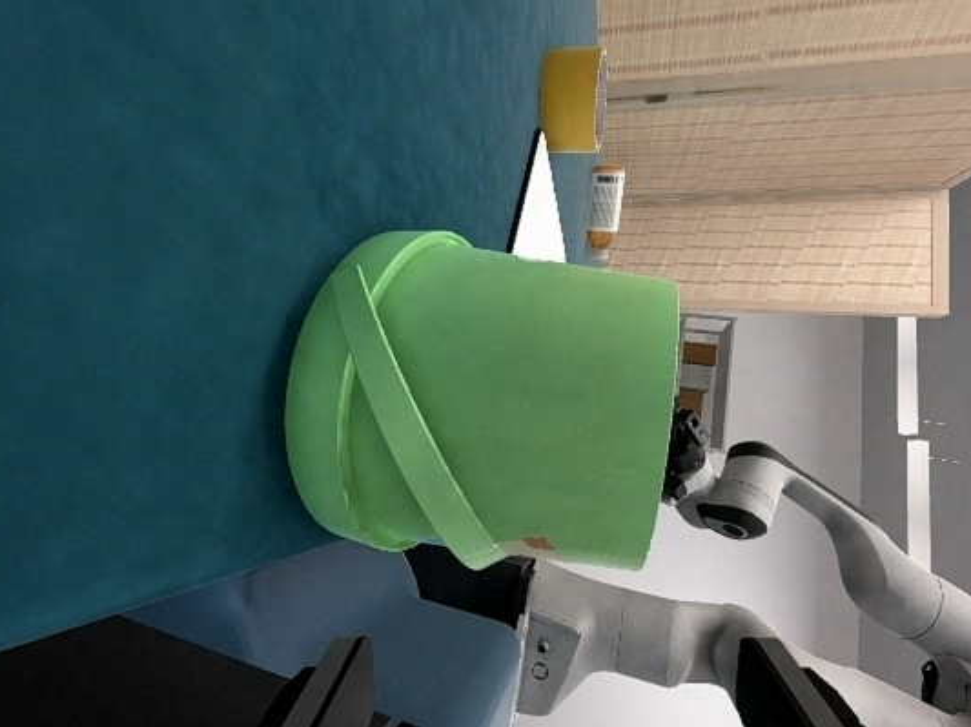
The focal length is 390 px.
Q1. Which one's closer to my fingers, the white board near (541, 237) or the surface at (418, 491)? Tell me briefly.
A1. Go with the surface at (418, 491).

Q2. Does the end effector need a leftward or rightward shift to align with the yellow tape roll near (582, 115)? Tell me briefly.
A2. Should be right.

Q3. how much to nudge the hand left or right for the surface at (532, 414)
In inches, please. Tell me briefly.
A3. I'd say 0.2 inches left.

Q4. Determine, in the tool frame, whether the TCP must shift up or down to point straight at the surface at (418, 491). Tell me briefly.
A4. Move up.

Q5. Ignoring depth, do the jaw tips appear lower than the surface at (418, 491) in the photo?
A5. Yes.

